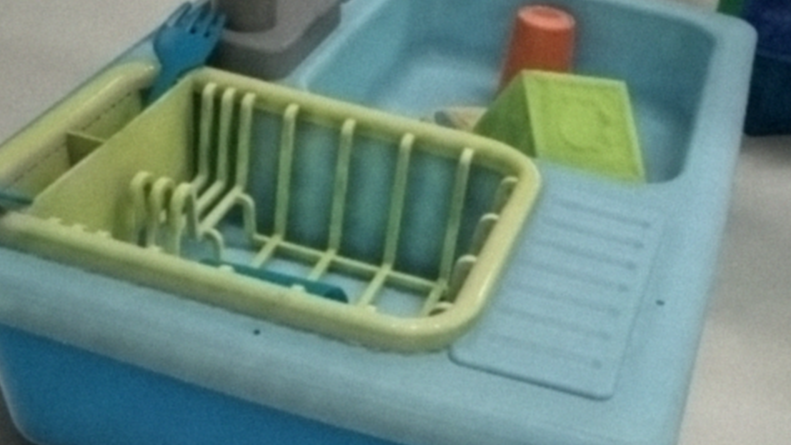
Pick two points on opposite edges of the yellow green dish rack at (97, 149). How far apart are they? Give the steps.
Physical size ≈ 18.3 cm
Edges: (18, 134), (507, 263)
Size in the image = √((507 − 18)² + (263 − 134)²) = 506 px
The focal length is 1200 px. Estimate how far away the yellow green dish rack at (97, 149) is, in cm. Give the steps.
Distance from the camera = focal length × physical size / size in the image = 1200 × 18.3 / 506 = 43.4 cm
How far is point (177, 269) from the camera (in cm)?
37.9
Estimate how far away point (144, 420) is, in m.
0.418
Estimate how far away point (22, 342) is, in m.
0.409
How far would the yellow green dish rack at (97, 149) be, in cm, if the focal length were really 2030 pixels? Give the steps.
Distance from the camera = focal length × physical size / size in the image = 2030 × 18.3 / 506 = 73.4 cm
